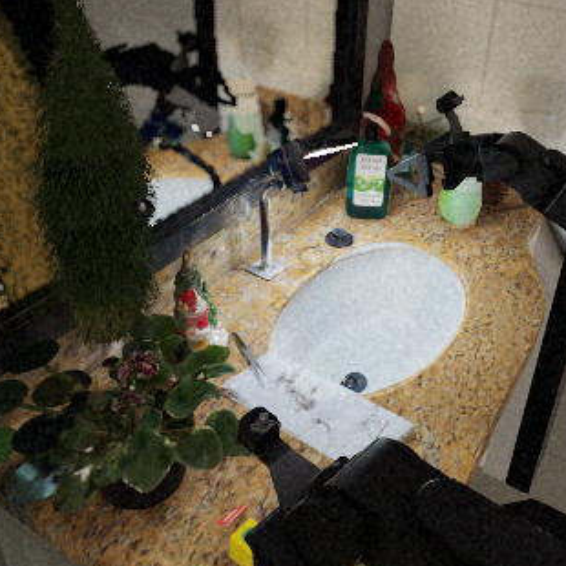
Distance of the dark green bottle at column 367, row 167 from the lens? 1135 millimetres.
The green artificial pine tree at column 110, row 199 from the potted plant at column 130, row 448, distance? 232 millimetres.
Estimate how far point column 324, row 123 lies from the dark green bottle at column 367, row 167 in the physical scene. 113 millimetres.
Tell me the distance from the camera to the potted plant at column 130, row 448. 652 millimetres.
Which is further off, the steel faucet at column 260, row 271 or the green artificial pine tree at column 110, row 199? The steel faucet.
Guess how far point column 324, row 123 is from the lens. 1158 millimetres.
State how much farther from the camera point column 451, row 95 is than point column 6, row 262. 209 millimetres.
